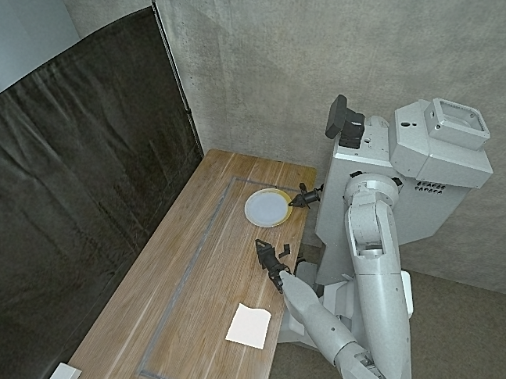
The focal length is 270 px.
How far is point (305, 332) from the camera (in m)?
1.49
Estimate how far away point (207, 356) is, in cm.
103.1
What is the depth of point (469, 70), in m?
1.12
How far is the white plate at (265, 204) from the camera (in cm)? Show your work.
Real size ≈ 25.9 cm
Opposite edges: (244, 207), (292, 207)
Apparent size = 292 - 244 = 48 px
Depth = focal length * real size / apparent size = 270 * 25.9 / 48 = 145.7 cm
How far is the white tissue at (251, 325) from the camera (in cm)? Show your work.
Real size ≈ 14.2 cm
Opposite edges: (232, 320), (266, 330)
Apparent size = sqrt((266 - 232)^2 + (330 - 320)^2) = 35 px
Depth = focal length * real size / apparent size = 270 * 14.2 / 35 = 109.5 cm
